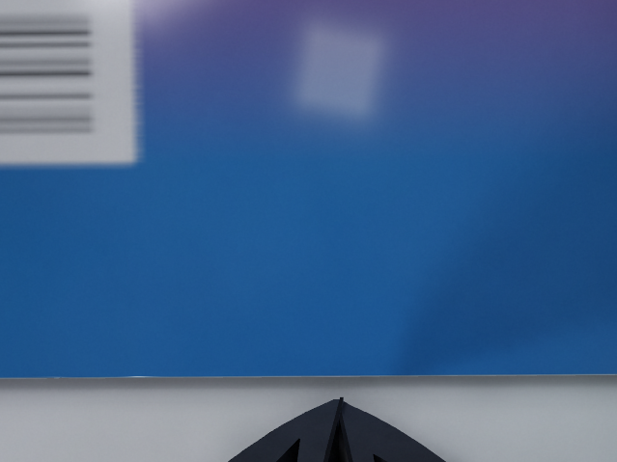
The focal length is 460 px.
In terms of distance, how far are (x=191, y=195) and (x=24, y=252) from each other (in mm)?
38

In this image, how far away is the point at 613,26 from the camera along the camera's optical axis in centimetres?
9.1

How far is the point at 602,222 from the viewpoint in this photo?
3.66 inches

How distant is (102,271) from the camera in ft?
0.326

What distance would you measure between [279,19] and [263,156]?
1.13 inches

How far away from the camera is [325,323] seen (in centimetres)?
9.7

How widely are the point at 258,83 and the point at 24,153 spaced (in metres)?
0.052

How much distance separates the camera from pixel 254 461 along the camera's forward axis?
6.5cm

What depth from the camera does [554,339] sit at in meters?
0.094

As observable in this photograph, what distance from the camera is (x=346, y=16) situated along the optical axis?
9.5 centimetres

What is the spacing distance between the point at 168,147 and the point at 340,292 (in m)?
0.048

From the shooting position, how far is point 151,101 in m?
0.097

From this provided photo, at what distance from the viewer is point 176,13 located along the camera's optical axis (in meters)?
0.097

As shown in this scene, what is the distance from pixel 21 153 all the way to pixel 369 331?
82mm

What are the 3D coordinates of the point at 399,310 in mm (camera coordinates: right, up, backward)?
(19, -17, -96)

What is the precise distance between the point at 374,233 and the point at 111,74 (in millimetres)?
65

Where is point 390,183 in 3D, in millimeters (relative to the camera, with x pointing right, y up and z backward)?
(17, 10, -95)

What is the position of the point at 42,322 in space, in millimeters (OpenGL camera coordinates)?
(-57, -20, -100)
